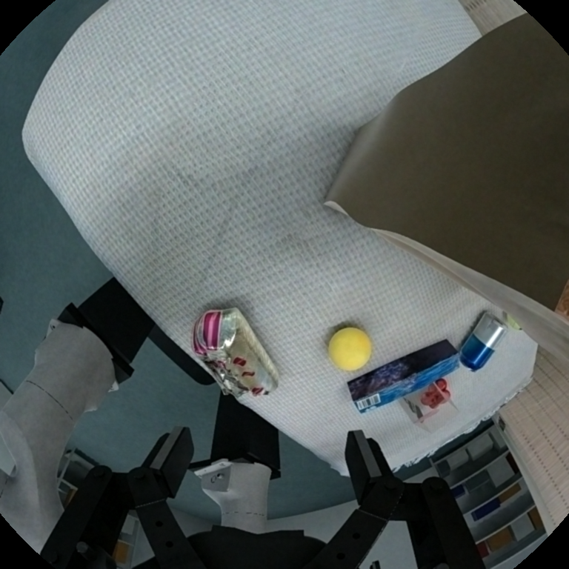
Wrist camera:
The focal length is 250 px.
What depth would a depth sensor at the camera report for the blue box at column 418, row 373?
It's roughly 36.7 cm from the lens.
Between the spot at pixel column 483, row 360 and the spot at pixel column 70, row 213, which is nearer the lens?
The spot at pixel column 70, row 213 is nearer.
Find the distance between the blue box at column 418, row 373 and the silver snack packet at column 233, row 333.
Somewhere around 31.3 cm.
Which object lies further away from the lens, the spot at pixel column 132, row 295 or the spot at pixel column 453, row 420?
Farther: the spot at pixel column 453, row 420
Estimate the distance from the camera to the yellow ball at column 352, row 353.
Approximately 32.0 cm.
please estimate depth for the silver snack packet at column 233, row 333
The camera is 29.4 cm from the silver snack packet at column 233, row 333.
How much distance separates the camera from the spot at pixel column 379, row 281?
Its depth is about 34.3 cm.
